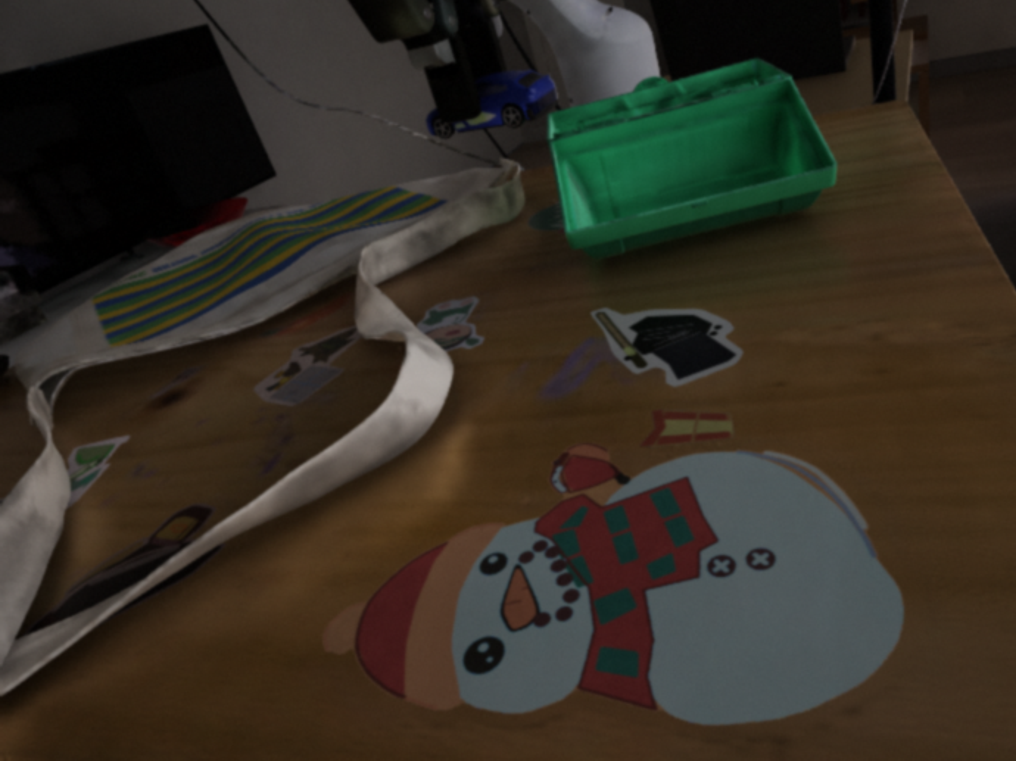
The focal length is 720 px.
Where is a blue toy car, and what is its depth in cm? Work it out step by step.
Pixel: (501, 100)
Opposite edges: (486, 75), (494, 127)
Apparent size = √((494 − 486)² + (127 − 75)²) = 53 px
Physical size ≈ 2.6 cm
Depth = focal length × physical size ÷ apparent size = 720 × 2.6 ÷ 53 = 35.3 cm
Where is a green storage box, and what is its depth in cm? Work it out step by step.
Pixel: (653, 165)
Opposite edges: (556, 184), (814, 122)
Apparent size = √((814 − 556)² + (184 − 122)²) = 265 px
Physical size ≈ 14.0 cm
Depth = focal length × physical size ÷ apparent size = 720 × 14.0 ÷ 265 = 38.0 cm
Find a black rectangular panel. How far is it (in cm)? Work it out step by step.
Pixel: (739, 12)
Opposite edges: (662, 46), (839, 1)
Apparent size = √((839 − 662)² + (46 − 1)²) = 183 px
Physical size ≈ 35.6 cm
Depth = focal length × physical size ÷ apparent size = 720 × 35.6 ÷ 183 = 140.1 cm
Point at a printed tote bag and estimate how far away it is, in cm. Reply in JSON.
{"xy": [186, 306], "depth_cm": 50.9}
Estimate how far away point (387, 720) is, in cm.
18.0
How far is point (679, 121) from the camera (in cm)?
40.5
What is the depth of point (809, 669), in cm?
16.3
